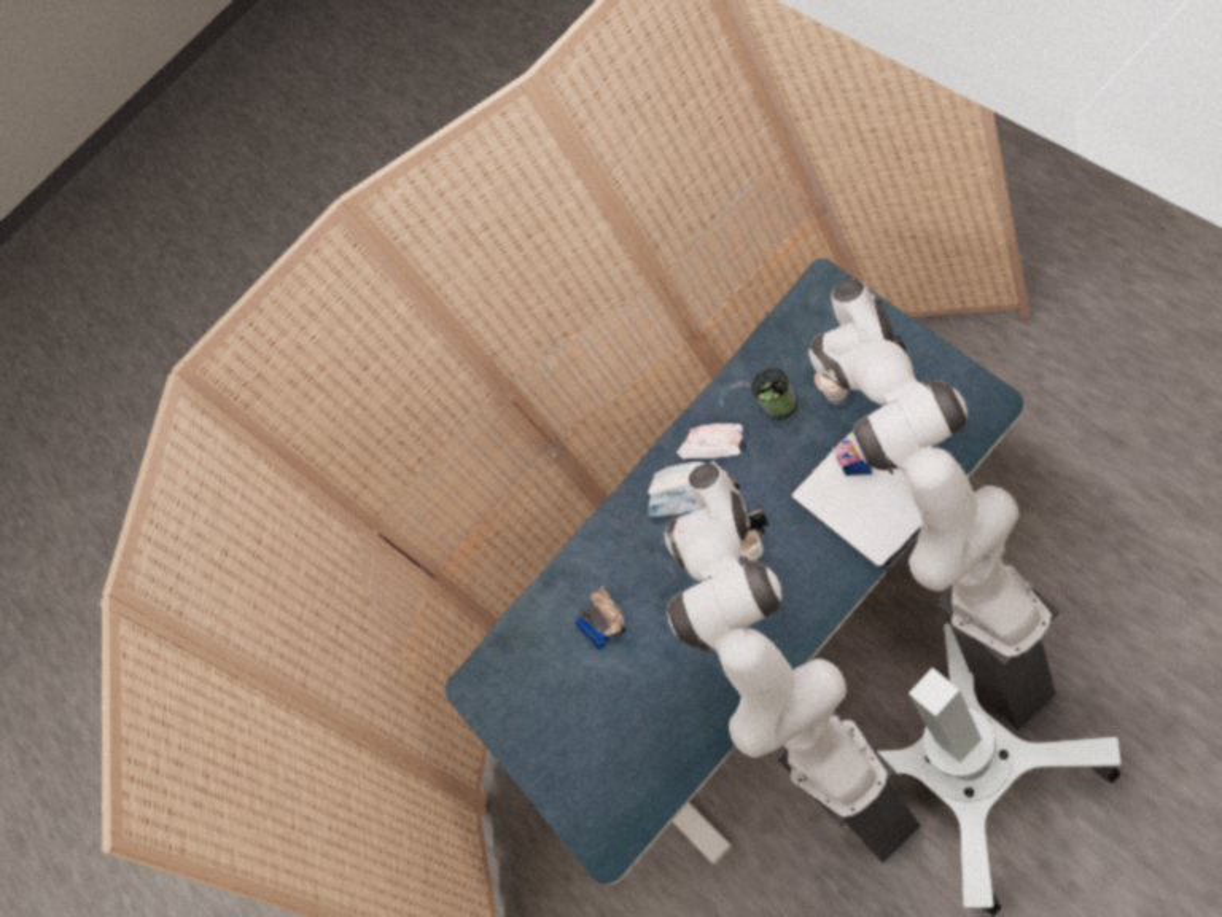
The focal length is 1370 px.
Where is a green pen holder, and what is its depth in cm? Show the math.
Pixel: (782, 409)
Edge pixels: (764, 371), (784, 418)
Size in pixels = √((784 - 764)² + (418 - 371)²) = 51 px
Real size ≈ 13.1 cm
Depth = focal length × real size / size in pixels = 1370 × 13.1 / 51 = 351.9 cm
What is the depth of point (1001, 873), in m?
3.48
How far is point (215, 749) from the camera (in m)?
2.81
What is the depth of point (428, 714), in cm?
378.3
